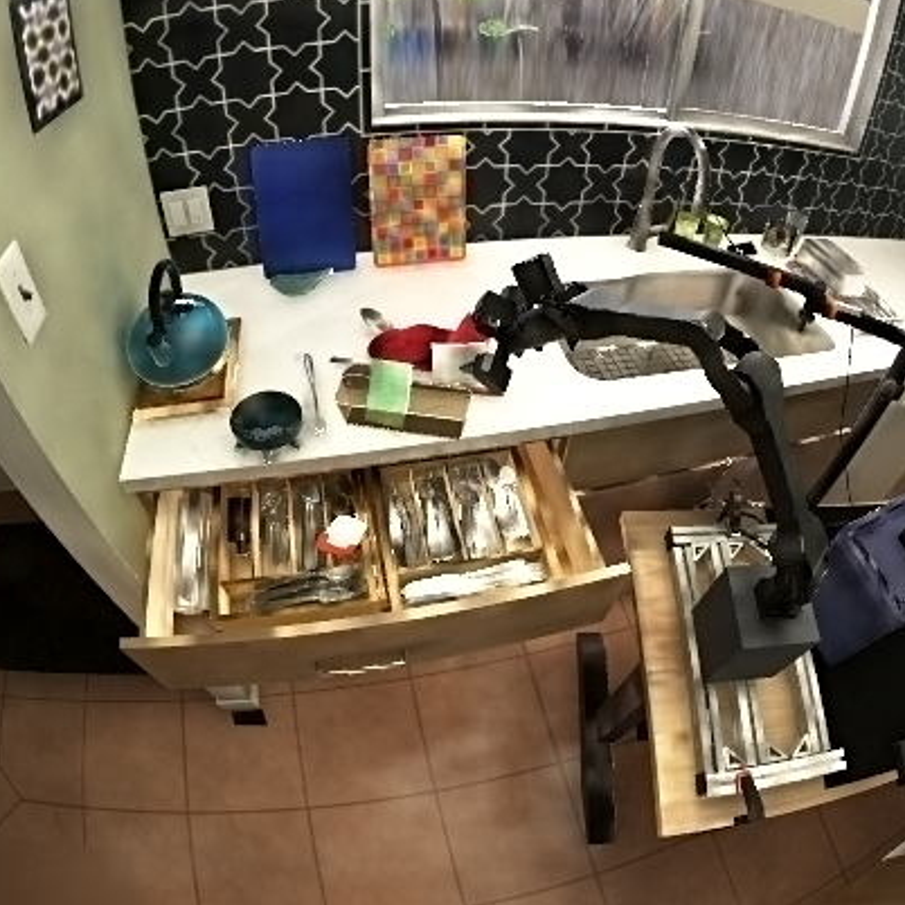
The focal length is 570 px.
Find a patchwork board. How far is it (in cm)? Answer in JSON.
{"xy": [426, 221], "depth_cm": 132.0}
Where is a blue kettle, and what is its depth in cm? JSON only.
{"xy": [174, 320], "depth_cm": 90.8}
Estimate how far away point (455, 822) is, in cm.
118.1
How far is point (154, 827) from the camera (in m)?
1.05
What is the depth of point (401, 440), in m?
0.95
